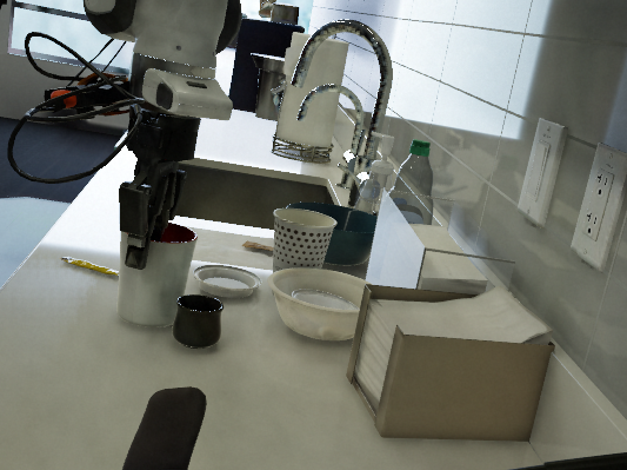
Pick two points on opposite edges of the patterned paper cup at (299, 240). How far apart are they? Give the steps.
Actual size ≈ 7.5 cm
Edges: (274, 240), (329, 240)
Size in pixels = 329 - 274 = 55 px
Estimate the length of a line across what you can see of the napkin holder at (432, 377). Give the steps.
Actual size ≈ 21.2 cm
Edges: (349, 358), (544, 377)
Size in pixels = sqrt((544 - 349)^2 + (377 - 358)^2) = 196 px
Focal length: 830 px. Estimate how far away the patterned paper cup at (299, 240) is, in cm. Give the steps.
Distance from the camera = focal length * actual size / size in pixels = 830 * 7.5 / 55 = 113.2 cm
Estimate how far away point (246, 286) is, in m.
1.157
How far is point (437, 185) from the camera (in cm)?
143.4
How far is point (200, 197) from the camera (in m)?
2.015
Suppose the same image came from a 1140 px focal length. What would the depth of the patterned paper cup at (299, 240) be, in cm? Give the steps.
Distance from the camera = focal length * actual size / size in pixels = 1140 * 7.5 / 55 = 155.5 cm
